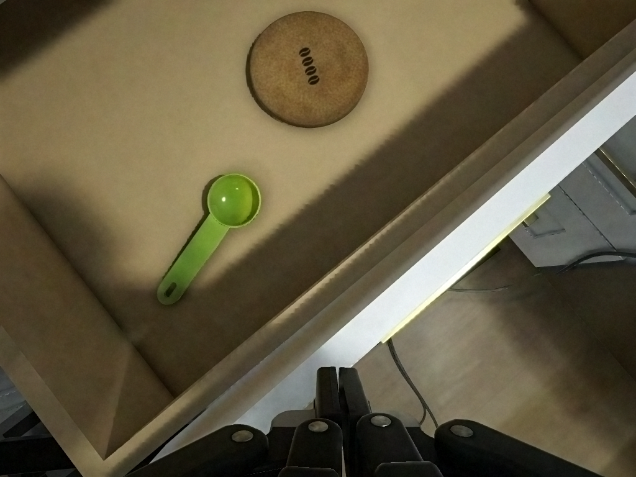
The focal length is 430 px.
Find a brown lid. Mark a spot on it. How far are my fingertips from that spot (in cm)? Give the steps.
Where the fingertips would meet: pixel (341, 397), depth ≈ 15.0 cm
Brown lid: pixel (317, 59), depth ≈ 34.8 cm
Ahead = object depth − fingertip depth = 34.8 − 15.0 = 19.8 cm
Right of the fingertips ≈ -0.9 cm
Down from the fingertips ≈ -20.1 cm
Straight-line distance = √(ahead² + right² + down²) = √(19.8² + (-0.9)² + (-20.1)²) = 28.2 cm
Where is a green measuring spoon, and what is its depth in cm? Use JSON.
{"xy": [234, 200], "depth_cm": 34.2}
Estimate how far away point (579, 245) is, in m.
0.757
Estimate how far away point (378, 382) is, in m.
1.044
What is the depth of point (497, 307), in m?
1.073
